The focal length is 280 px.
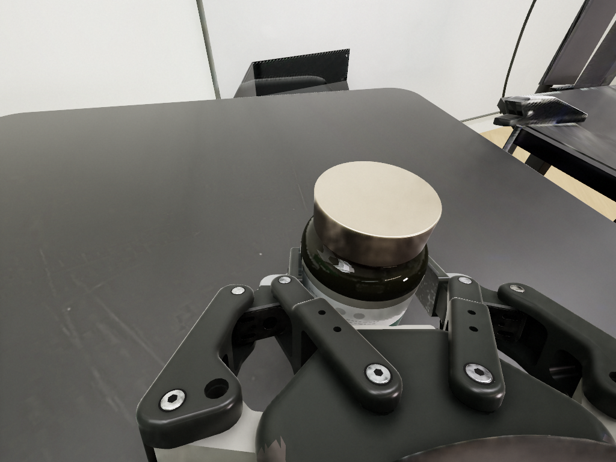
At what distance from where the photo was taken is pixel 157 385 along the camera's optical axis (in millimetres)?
71

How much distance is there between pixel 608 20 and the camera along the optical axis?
2.007 feet

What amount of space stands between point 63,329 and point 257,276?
0.447ft

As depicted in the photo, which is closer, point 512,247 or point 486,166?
point 512,247

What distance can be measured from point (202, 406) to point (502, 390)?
0.231 ft

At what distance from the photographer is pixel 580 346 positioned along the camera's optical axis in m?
0.089

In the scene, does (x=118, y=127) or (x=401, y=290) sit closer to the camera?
(x=401, y=290)

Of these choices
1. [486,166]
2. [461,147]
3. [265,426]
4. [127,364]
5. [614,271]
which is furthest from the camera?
[461,147]

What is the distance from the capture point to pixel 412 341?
0.090 meters

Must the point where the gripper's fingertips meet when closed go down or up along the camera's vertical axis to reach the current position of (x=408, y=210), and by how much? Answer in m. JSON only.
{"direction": "up", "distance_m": 0.024}

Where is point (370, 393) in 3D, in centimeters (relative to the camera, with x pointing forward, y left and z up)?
(6.6, -1.4, -3.8)

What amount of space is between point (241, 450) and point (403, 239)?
7.9 cm

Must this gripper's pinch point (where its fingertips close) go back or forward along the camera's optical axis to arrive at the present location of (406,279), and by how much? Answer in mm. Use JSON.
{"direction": "back", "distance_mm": 49}

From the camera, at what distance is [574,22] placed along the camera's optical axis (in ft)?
1.943

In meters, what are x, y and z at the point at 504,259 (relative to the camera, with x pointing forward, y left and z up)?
(0.251, -0.173, -0.025)

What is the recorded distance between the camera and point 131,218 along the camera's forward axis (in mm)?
277

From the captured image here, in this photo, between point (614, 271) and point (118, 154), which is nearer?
point (614, 271)

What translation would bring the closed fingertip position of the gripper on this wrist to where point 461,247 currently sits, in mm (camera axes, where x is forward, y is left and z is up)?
(89, -113, 1)

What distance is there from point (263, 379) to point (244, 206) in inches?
6.71

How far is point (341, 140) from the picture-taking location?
399 mm

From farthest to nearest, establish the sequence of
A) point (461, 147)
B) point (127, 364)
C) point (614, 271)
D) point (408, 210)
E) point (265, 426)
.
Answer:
point (461, 147) > point (614, 271) > point (127, 364) > point (408, 210) > point (265, 426)

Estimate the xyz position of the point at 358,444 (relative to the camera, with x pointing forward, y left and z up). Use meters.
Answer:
(0.061, -0.011, -0.046)

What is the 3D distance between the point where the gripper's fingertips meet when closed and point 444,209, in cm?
17.6

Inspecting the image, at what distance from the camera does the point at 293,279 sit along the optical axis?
0.119 metres

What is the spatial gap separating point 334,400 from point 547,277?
25.6cm

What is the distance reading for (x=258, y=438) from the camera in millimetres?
64

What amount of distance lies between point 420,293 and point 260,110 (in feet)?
1.366
